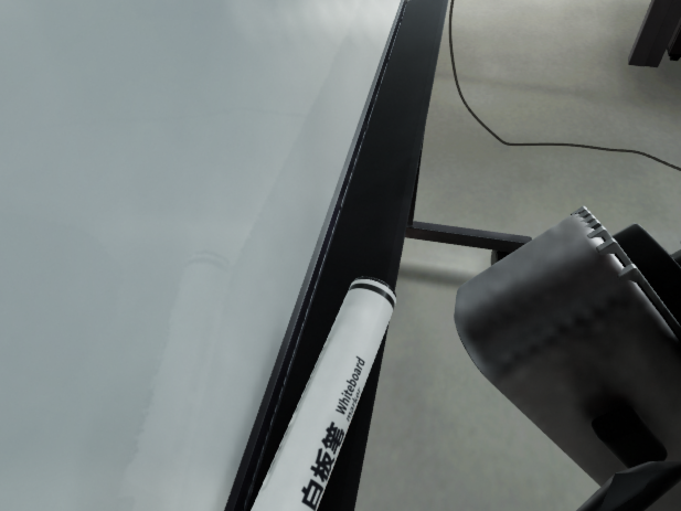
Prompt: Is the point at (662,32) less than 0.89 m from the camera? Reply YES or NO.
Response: NO

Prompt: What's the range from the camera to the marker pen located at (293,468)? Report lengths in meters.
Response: 0.128

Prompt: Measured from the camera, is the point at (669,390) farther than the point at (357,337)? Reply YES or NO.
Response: NO

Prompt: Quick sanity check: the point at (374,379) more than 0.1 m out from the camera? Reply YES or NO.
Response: YES

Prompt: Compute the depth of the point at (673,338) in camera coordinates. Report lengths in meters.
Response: 0.064

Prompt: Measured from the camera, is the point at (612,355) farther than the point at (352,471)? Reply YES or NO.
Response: NO

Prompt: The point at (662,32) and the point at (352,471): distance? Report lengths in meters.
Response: 1.859

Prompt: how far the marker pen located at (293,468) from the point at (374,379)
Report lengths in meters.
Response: 0.055

